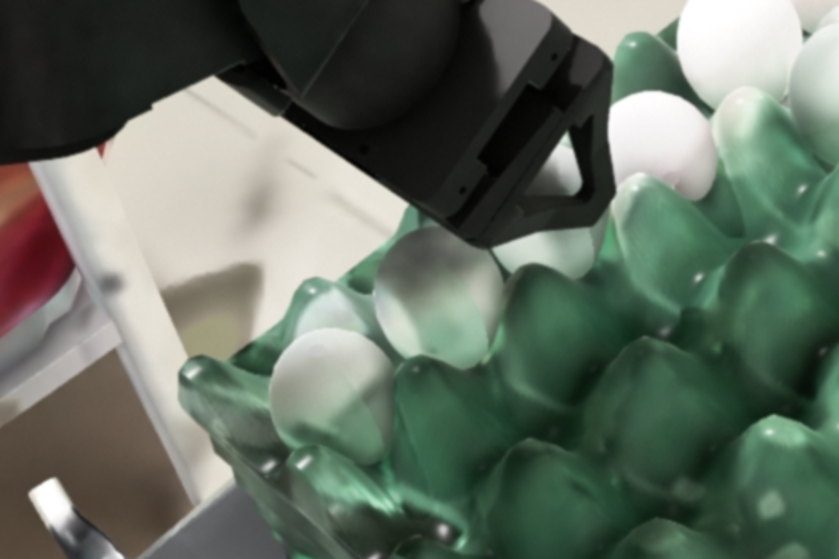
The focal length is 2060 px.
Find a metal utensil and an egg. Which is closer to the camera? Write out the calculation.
Metal utensil: at (92, 558), depth ≈ 71.7 cm
Egg: at (309, 385), depth ≈ 63.5 cm
Depths: 63.5 < 71.7
Closer to the camera: egg
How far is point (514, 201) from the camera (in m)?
0.592
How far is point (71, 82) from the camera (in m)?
0.502
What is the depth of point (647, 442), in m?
0.625
